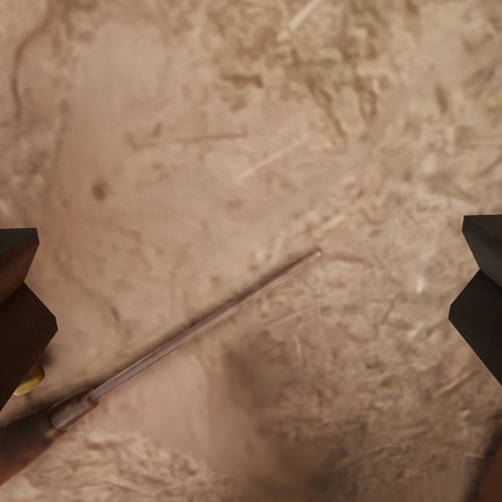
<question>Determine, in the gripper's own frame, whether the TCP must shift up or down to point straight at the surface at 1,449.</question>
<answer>down</answer>
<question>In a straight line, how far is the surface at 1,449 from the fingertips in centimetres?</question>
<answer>30.4</answer>
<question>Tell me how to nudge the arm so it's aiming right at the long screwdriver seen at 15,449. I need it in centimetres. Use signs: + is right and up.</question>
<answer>(-15.9, -20.6)</answer>
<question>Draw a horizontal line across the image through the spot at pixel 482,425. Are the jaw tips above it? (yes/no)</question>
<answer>Yes.</answer>
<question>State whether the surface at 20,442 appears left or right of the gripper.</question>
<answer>left</answer>
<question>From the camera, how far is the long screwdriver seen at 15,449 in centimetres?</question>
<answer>31.2</answer>
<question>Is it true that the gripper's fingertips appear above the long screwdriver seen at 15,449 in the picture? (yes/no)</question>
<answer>Yes.</answer>
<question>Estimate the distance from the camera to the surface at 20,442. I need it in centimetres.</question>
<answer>31.3</answer>
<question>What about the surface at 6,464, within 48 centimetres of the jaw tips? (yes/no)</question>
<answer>Yes.</answer>
